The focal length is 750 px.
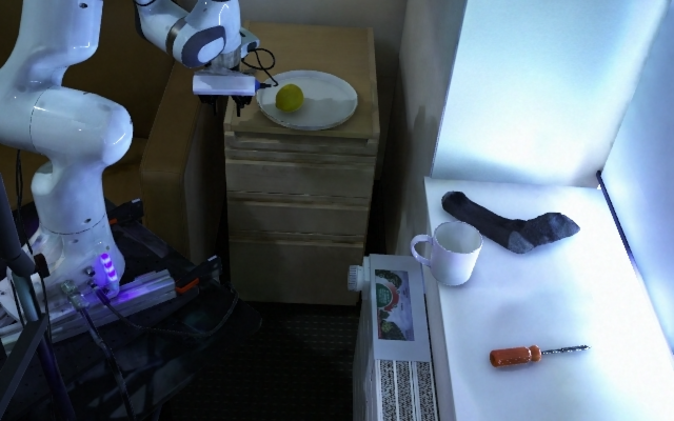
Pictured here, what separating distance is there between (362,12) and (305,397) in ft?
3.828

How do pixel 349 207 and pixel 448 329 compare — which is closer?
pixel 448 329

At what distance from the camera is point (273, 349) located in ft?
7.364

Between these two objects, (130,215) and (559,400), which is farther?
(130,215)

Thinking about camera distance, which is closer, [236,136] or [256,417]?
[236,136]

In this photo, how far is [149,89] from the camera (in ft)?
7.231

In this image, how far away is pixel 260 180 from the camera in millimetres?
1954

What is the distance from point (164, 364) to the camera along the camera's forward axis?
4.258 ft

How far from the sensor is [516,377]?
1.290 m

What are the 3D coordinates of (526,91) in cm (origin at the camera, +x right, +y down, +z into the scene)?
(38.8, -24.5, 153.3)

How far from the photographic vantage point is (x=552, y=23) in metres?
1.432

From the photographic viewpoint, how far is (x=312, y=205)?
79.55 inches

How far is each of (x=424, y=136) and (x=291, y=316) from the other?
0.838m

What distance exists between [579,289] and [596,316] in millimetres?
68

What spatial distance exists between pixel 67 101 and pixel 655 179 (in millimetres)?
1038

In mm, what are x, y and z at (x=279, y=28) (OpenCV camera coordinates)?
(-172, -546, 2242)

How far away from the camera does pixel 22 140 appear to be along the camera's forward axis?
3.674 feet
